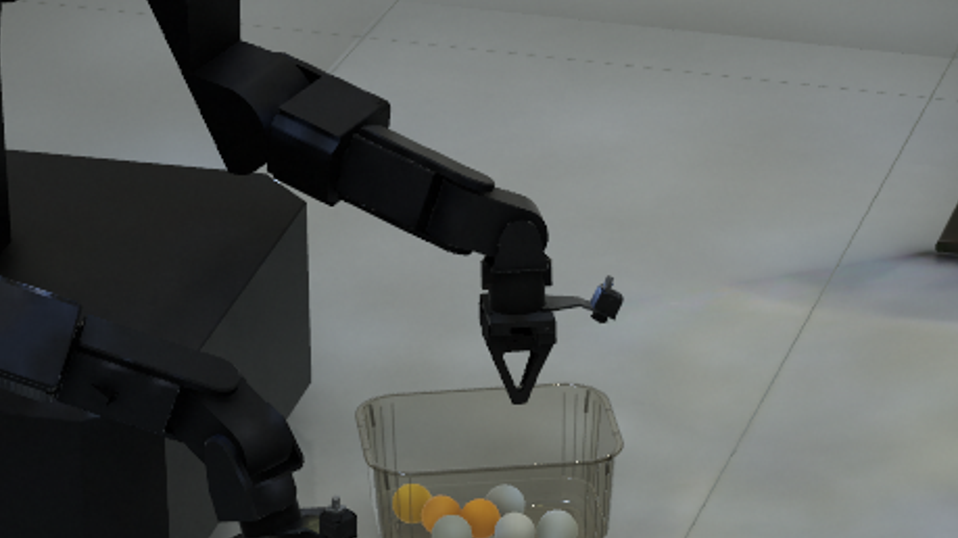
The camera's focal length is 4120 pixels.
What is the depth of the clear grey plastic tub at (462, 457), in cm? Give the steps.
Actual span: about 23.9 cm
Edges: (369, 485), (613, 470)
Apparent span = sqrt((613 - 369)^2 + (485 - 470)^2) = 244 px
Depth = focal length * actual span / apparent span = 4120 * 23.9 / 244 = 403.6 cm
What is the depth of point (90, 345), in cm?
367.2
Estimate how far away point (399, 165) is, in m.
4.08
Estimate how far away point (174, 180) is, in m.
4.33
